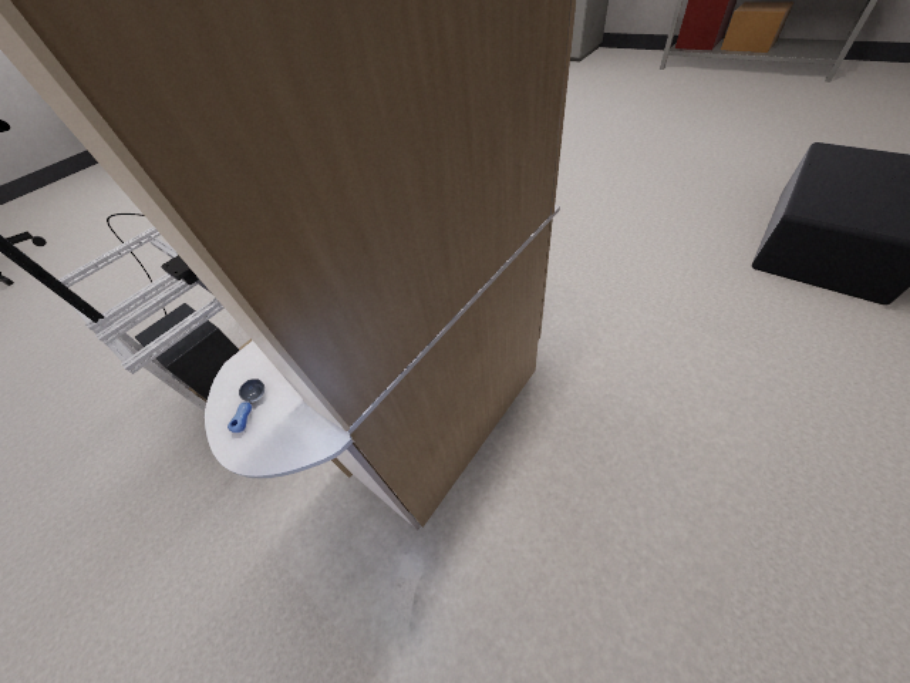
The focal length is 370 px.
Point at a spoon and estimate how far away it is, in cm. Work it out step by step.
Position in the image: (252, 390)
Edges: (231, 431), (258, 378)
Apparent size = √((258 - 231)² + (431 - 378)²) = 59 px
Actual size ≈ 8.5 cm
Depth = focal length · actual size / apparent size = 370 · 8.5 / 59 = 53.3 cm
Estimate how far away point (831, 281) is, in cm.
125.6
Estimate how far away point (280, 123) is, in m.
0.28
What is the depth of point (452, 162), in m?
0.45
